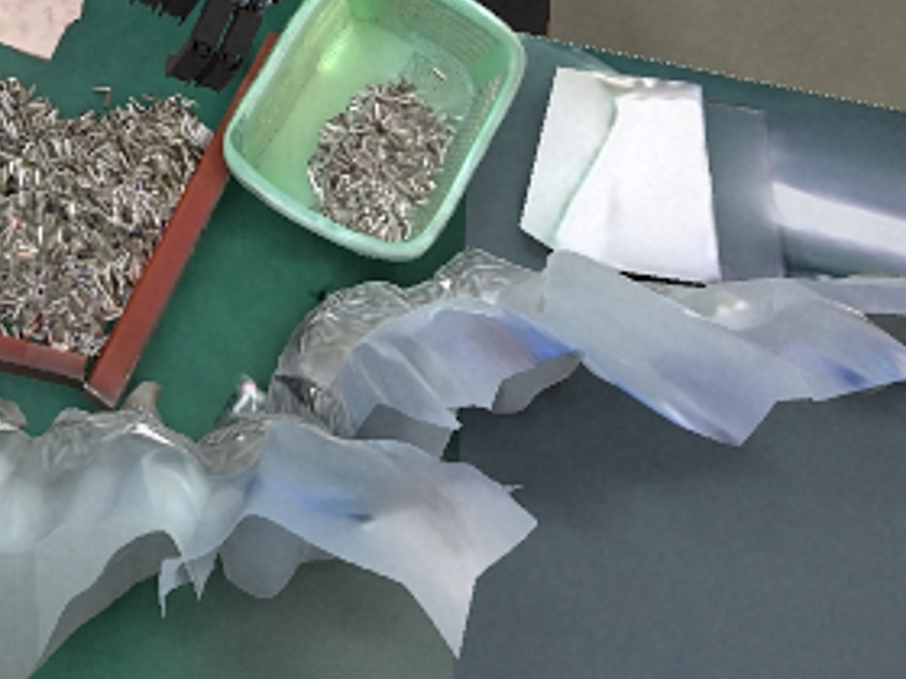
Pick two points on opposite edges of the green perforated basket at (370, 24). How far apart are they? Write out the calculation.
Physical span ≈ 22.3 cm
Opposite edges: (272, 47), (478, 162)
Span in pixels = √((478 − 272)² + (162 − 47)²) = 236 px
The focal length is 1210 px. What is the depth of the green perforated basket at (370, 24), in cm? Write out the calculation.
Distance from the camera = focal length × physical span ÷ span in pixels = 1210 × 22.3 ÷ 236 = 114.3 cm
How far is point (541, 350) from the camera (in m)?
0.920
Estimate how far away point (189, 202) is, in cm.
109.5
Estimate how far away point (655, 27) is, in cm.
237.5
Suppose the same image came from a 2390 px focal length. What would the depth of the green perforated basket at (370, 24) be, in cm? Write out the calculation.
Distance from the camera = focal length × physical span ÷ span in pixels = 2390 × 22.3 ÷ 236 = 225.8 cm
